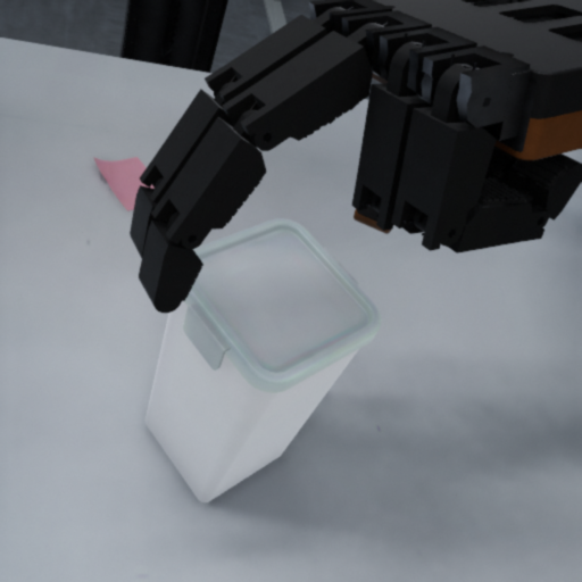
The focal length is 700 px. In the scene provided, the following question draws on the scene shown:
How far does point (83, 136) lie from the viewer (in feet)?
2.326

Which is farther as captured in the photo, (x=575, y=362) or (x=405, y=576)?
(x=575, y=362)

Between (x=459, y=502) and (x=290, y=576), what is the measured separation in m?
0.162

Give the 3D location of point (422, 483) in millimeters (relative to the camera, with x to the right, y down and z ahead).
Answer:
(107, 157, 571)

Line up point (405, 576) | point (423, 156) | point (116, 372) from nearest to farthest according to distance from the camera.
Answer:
point (423, 156) → point (405, 576) → point (116, 372)

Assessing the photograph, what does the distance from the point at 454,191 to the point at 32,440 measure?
36.7 centimetres

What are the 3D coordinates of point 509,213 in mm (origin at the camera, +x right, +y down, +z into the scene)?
(89, -32, 285)

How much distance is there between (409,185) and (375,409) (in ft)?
1.182

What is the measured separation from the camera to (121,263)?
62.1cm

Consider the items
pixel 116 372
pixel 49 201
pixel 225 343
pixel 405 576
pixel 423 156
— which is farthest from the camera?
pixel 49 201

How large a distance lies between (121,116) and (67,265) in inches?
8.63

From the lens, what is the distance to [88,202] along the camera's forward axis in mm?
654

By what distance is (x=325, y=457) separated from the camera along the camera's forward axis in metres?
0.559

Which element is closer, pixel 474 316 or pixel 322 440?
pixel 322 440

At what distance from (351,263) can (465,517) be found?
26.9 centimetres

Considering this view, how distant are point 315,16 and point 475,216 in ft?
0.397

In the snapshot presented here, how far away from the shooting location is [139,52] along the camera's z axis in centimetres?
117.2

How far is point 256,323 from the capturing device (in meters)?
0.393

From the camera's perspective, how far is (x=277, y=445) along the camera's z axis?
1.651ft

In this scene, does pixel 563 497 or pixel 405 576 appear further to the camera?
pixel 563 497

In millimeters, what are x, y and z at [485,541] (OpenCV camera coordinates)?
(154, 198, 554)

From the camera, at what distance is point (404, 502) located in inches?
21.81

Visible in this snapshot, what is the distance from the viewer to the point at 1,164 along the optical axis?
65.2 centimetres
